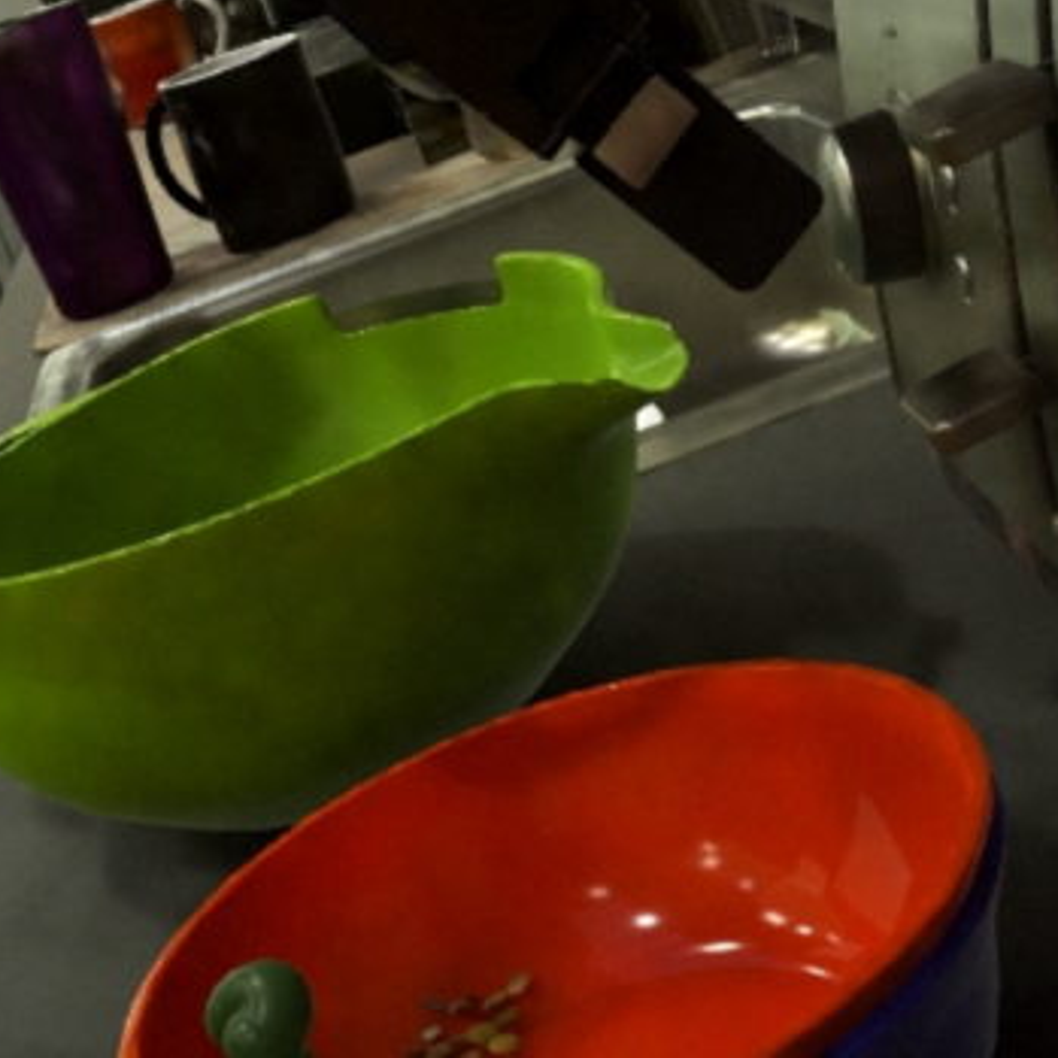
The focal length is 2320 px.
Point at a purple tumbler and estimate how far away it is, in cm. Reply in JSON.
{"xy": [89, 259], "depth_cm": 123.0}
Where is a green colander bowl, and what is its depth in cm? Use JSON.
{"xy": [271, 501], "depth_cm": 46.1}
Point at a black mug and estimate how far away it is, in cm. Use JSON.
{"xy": [271, 147], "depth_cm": 124.2}
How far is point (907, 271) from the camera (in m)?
0.47
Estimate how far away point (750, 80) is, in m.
1.25
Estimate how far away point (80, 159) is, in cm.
121.4
